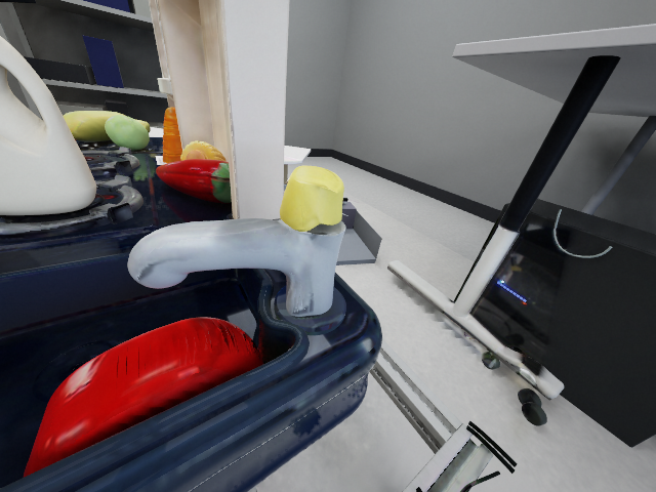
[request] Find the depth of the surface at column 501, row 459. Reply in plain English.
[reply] The camera is 27.0 cm from the surface at column 501, row 459.
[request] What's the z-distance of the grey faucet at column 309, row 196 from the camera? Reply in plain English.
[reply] That's 7.4 cm.
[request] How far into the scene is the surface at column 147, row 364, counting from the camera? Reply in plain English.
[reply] Its depth is about 6.9 cm.
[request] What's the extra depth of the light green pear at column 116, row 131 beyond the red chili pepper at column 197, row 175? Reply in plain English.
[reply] That's about 9.5 cm.
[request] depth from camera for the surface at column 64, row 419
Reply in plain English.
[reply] I'd say 6.1 cm.
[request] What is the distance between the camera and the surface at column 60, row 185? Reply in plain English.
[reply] That's 12.3 cm.
